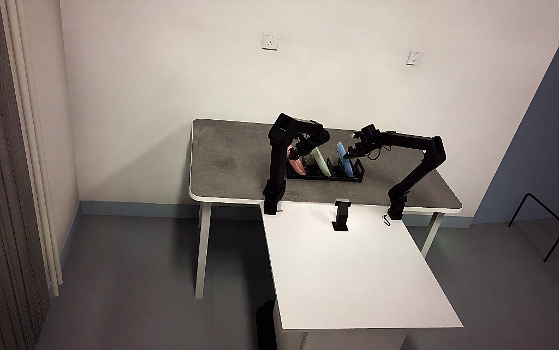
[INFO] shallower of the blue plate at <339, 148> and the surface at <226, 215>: The blue plate at <339, 148>.
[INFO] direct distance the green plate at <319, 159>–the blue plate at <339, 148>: 0.13 m.
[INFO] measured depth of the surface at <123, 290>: 2.50 m.
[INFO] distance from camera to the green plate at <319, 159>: 2.24 m.
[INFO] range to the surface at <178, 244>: 2.87 m.
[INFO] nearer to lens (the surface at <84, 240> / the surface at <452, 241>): The surface at <84, 240>.
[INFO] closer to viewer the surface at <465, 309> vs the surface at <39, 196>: The surface at <39, 196>.
